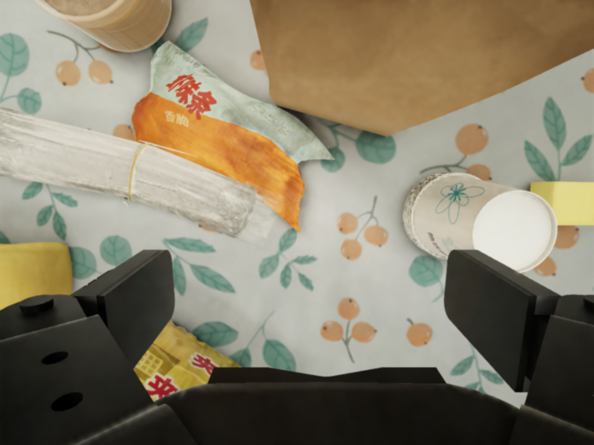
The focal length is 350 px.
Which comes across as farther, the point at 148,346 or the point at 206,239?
the point at 206,239

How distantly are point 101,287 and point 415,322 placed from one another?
305 mm

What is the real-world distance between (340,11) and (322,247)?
0.213 meters

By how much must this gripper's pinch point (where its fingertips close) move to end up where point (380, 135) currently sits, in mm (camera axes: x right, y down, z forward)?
(69, -93, 187)

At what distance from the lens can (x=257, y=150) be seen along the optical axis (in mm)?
283

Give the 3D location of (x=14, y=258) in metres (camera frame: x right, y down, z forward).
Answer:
(-0.230, 0.029, 0.282)

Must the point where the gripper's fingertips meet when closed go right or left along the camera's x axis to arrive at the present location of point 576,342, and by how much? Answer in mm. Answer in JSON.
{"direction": "right", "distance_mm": 30}

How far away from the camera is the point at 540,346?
0.224 ft

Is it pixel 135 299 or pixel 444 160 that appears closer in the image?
pixel 135 299

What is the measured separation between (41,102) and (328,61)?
0.267m

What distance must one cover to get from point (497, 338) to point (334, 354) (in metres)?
0.268

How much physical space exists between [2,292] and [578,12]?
15.50 inches

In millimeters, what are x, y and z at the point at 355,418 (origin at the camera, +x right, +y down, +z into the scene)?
(6, 21, 38)

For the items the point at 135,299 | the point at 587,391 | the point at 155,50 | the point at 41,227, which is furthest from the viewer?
the point at 41,227

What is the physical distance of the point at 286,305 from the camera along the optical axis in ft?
1.061

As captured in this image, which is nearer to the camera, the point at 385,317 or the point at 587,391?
the point at 587,391

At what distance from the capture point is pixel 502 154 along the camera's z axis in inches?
11.94

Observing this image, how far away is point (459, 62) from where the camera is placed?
0.474ft

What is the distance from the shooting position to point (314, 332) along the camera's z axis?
32.6 cm

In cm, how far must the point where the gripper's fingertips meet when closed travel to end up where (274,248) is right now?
20.3

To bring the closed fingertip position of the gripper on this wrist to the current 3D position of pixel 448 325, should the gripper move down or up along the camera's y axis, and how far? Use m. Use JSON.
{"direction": "down", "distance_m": 0.080}

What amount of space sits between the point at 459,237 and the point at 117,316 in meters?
0.208

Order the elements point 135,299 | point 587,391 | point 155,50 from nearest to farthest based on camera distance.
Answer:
point 587,391, point 135,299, point 155,50

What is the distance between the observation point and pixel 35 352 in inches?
1.56

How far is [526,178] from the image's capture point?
306 millimetres

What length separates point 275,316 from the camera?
32.5cm

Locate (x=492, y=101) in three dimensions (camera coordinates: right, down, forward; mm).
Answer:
(168, -104, 297)
